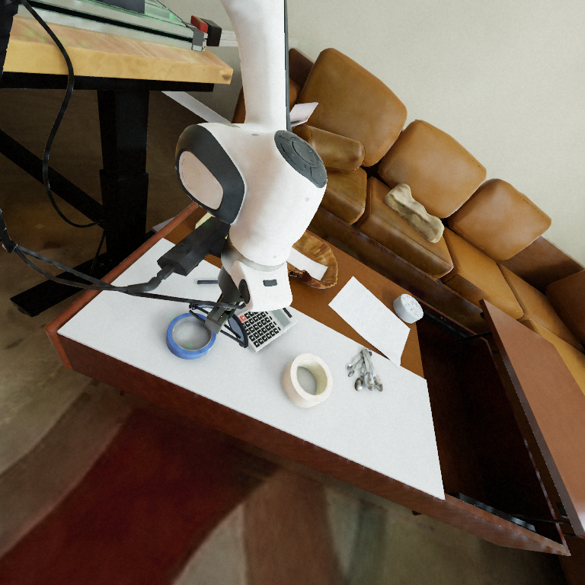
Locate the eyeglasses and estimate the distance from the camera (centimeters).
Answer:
[243, 338], 50.7 centimeters

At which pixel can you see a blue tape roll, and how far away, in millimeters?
(179, 352), 463 millimeters

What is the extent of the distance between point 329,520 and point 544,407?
76.0 cm

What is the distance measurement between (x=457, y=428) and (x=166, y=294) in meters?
1.152

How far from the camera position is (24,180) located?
103.6 centimetres

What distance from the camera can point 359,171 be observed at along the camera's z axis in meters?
1.642

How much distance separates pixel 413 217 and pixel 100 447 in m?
1.681

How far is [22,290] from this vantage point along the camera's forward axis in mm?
815

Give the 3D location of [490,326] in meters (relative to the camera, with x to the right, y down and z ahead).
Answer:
(0.726, 0.124, 0.911)

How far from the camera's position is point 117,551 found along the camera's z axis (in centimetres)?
60.4

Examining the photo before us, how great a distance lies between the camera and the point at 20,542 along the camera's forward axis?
0.550 m

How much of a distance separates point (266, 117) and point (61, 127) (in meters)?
1.631

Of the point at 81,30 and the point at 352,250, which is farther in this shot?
the point at 352,250

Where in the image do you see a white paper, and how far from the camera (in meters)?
[356, 295], 0.874 meters

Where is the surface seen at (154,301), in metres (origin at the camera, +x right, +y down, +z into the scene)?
(-0.289, 0.018, 0.521)

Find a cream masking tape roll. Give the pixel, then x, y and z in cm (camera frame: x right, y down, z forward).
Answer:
[314,364], at (5.2, 16.7, 57.6)

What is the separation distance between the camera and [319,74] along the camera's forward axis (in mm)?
1396

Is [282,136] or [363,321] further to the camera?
[363,321]

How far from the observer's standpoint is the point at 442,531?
100.7cm

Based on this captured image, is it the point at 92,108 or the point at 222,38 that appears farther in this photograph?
the point at 92,108

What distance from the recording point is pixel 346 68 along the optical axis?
1368 millimetres

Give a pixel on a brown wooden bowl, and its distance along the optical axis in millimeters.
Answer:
(318, 254), 867 millimeters
